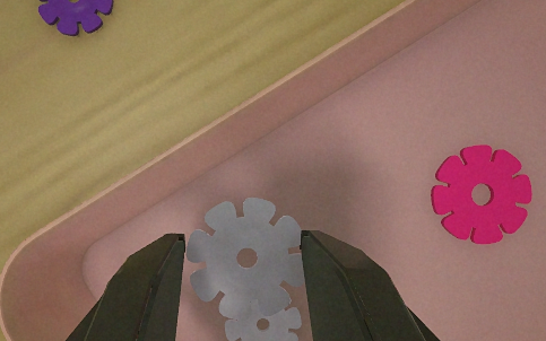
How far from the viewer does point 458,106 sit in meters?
0.16

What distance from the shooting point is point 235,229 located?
8.8 cm

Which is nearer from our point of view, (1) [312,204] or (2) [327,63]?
(2) [327,63]

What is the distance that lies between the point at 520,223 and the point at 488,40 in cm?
7.9

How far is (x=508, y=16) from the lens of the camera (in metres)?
0.16

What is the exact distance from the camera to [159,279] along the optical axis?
57mm

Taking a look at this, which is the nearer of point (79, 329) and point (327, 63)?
point (79, 329)

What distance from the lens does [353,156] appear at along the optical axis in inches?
5.89

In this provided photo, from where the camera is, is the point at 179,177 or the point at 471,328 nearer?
the point at 179,177

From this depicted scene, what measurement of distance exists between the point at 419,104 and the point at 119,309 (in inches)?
5.67

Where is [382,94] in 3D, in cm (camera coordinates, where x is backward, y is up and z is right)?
(-15.3, 3.2, 4.5)

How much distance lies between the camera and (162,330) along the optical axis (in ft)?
0.19

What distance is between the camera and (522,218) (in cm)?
15.5

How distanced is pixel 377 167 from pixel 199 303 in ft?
0.31

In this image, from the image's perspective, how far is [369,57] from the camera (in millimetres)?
135

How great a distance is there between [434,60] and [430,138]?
0.03 meters

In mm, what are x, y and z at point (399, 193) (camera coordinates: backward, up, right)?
(-151, -10, 52)
